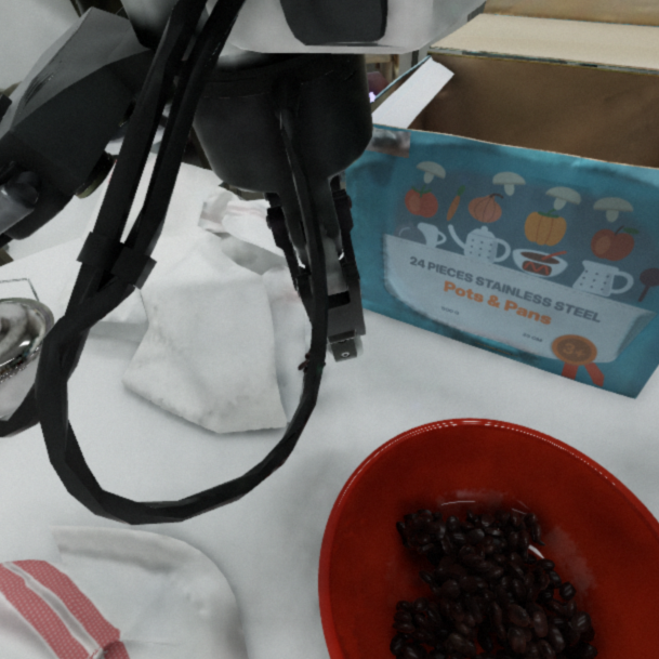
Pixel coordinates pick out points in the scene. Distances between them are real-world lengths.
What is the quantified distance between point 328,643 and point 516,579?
101 millimetres

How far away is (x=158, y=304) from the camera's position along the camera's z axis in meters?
0.353

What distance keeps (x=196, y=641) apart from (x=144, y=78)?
9.86 inches

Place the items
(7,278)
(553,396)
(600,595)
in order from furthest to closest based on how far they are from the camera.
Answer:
1. (7,278)
2. (553,396)
3. (600,595)

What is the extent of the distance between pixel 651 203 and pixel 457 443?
0.164 metres

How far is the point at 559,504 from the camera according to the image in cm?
24.7

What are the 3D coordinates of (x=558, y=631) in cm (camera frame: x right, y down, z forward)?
(10.7, 14.0, 20.8)

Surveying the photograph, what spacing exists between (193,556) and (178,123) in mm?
241

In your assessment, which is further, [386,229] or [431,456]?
[386,229]

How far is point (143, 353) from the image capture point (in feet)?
1.158

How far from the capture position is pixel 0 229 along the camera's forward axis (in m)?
0.126

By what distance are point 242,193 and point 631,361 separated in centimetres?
194.2

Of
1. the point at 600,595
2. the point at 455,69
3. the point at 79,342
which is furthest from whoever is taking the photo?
the point at 455,69

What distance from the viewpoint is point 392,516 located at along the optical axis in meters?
0.255

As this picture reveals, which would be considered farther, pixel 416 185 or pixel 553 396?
pixel 553 396

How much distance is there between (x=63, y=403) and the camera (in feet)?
0.285

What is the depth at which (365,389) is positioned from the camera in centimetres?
34.2

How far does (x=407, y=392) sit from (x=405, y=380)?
0.011 m

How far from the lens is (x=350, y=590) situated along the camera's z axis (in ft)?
0.717

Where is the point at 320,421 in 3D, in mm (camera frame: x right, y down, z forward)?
(-6, 66, 324)

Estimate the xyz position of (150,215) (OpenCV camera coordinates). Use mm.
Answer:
(-34, -22, 89)

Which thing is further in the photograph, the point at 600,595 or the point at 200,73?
the point at 600,595

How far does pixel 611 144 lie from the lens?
1.181 ft
